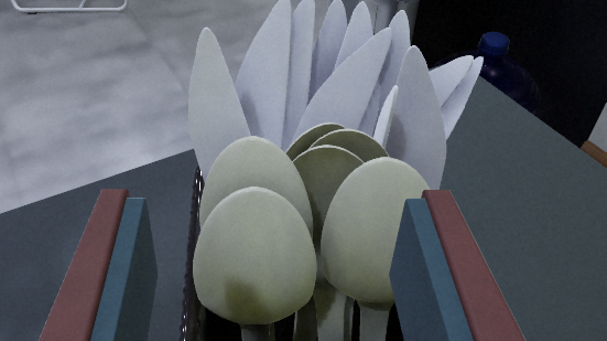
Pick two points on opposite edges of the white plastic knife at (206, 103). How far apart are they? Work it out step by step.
Real size ≈ 1.7 cm
Opposite edges: (188, 110), (236, 94)
Size in pixels = √((236 − 188)² + (110 − 94)²) = 51 px
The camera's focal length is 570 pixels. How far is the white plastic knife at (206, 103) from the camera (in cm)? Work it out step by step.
Distance = focal length × real size ÷ size in pixels = 570 × 1.7 ÷ 51 = 19.0 cm
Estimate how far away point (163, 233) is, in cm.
36.3
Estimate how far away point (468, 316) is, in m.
0.074
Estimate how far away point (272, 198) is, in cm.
13.9
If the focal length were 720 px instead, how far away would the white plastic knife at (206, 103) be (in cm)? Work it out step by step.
Distance = focal length × real size ÷ size in pixels = 720 × 1.7 ÷ 51 = 24.0 cm
